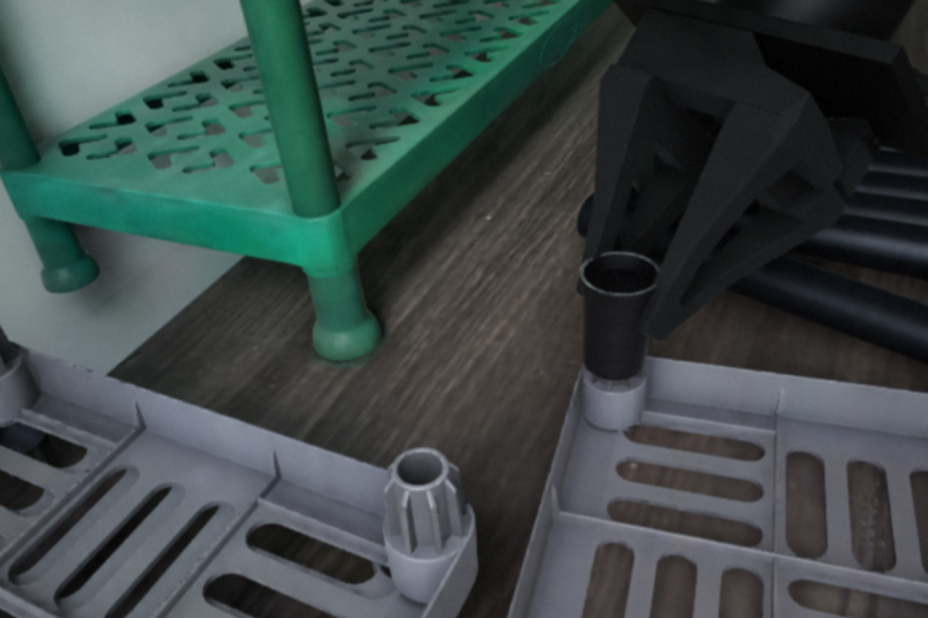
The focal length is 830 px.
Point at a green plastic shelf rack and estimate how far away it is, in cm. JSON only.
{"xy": [163, 203], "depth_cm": 37.0}
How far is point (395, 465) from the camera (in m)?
0.206
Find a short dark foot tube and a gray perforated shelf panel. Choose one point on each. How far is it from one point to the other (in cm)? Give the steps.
Short dark foot tube: pixel (607, 348), depth: about 29.3 cm
Gray perforated shelf panel: pixel (568, 503), depth: about 28.9 cm
Offset across the image: about 5.5 cm
Depth offset = 29.3 - 28.9 = 0.4 cm
Total distance = sqrt(offset across the image^2 + depth offset^2) = sqrt(5.5^2 + 0.4^2) = 5.5 cm
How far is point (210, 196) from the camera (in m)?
0.360
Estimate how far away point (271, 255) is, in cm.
35.5
